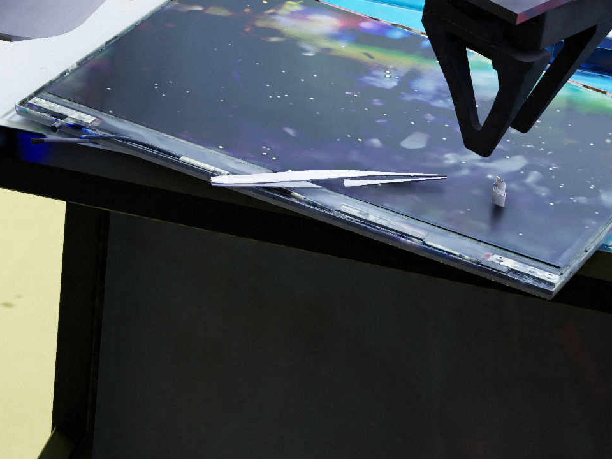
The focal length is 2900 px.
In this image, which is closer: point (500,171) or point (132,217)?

point (500,171)

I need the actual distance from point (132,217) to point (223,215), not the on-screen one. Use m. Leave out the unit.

0.77

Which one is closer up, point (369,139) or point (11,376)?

point (369,139)

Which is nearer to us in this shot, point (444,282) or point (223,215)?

point (223,215)

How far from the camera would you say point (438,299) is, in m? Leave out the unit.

2.27

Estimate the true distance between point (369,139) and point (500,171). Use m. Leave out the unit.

0.07

